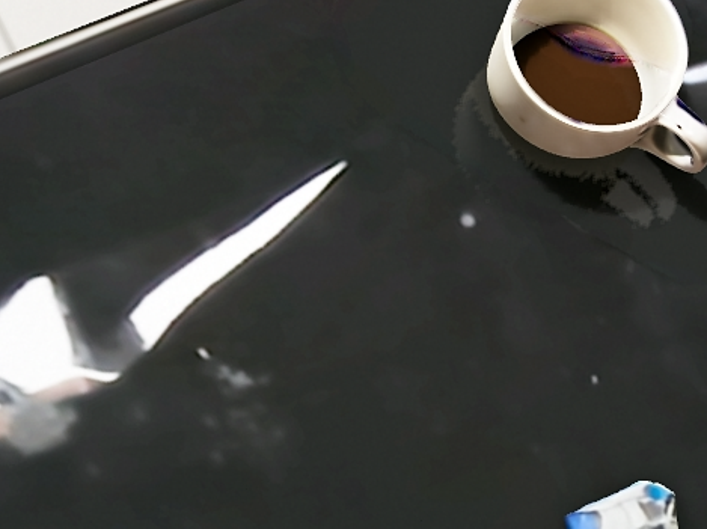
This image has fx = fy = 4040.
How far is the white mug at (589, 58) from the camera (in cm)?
190.5
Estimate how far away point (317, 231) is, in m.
1.897
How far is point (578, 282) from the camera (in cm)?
191.4
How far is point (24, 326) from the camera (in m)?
1.851
